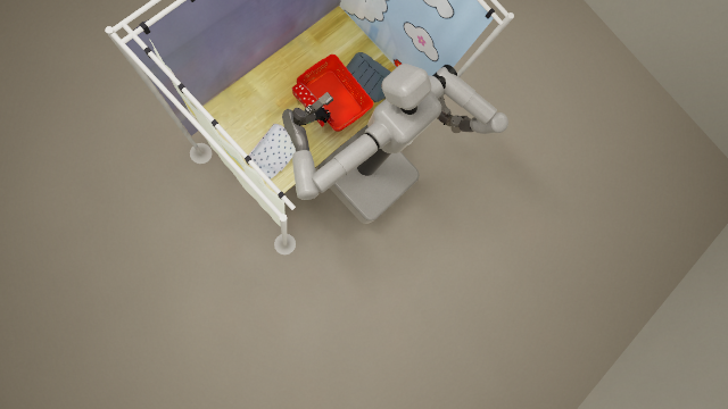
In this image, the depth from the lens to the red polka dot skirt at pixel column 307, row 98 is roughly 7.3 feet.
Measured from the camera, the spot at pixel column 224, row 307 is 9.5 feet away.
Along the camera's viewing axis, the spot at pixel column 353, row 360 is 9.8 feet out.
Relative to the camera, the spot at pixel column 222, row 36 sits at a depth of 6.2 feet.
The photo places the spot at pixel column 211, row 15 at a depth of 5.6 feet.
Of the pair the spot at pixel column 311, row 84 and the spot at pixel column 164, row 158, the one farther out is the spot at pixel column 164, row 158.
